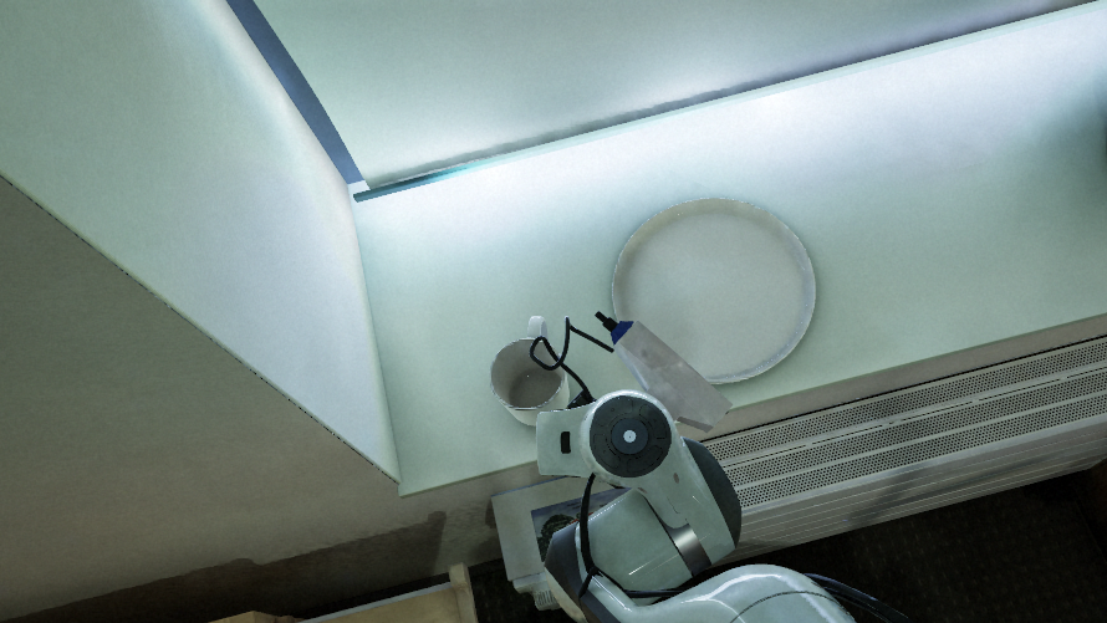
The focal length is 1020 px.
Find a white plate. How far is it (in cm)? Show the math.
Location: (710, 290)
Endpoints: (637, 230), (800, 338)
Apparent size = sqrt((800 - 637)^2 + (338 - 230)^2) = 196 px
True size: about 26.3 cm
Depth = focal length * true size / apparent size = 1020 * 26.3 / 196 = 136.9 cm
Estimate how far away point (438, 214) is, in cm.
142.5
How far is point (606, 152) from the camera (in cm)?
143.7
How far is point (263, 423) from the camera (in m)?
0.987
